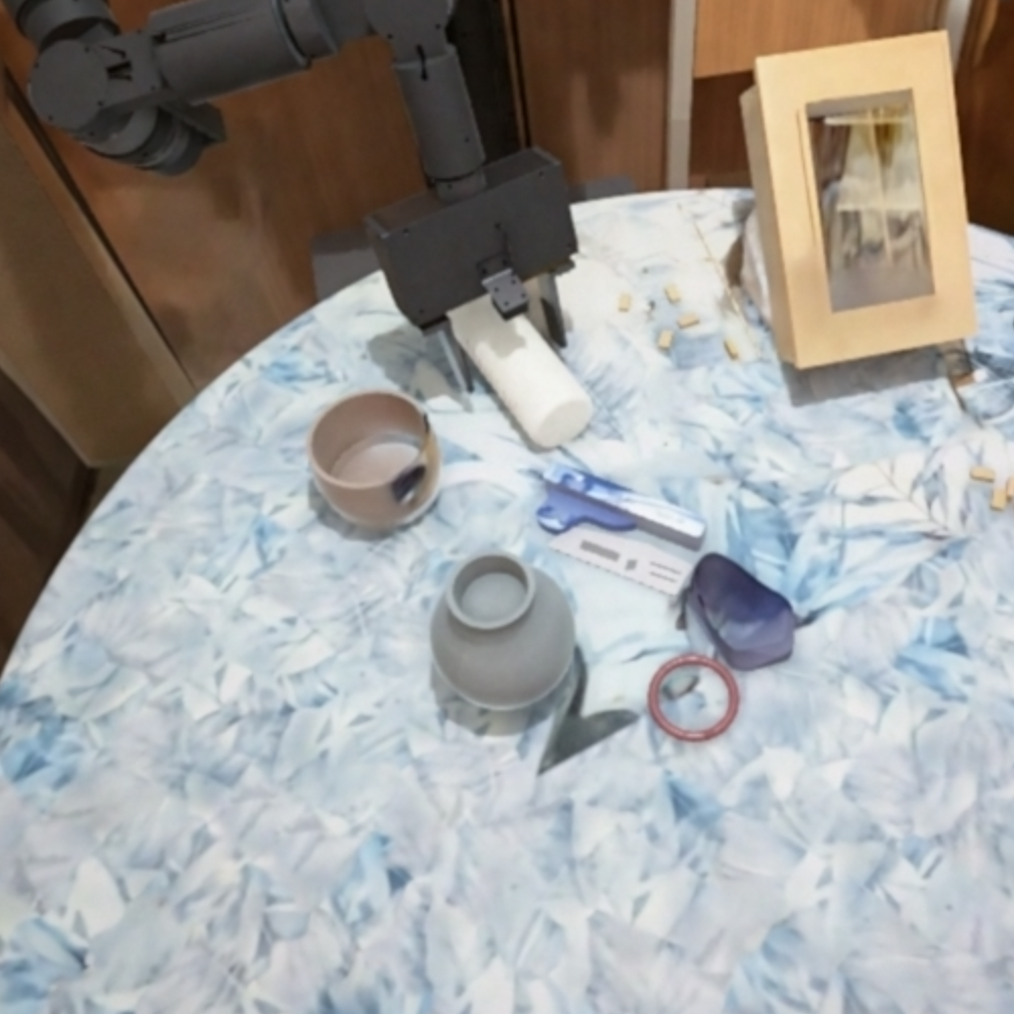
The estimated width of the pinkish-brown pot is 3.9 inches.
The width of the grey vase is 4.0 inches.
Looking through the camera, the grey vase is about 26.1 inches away.
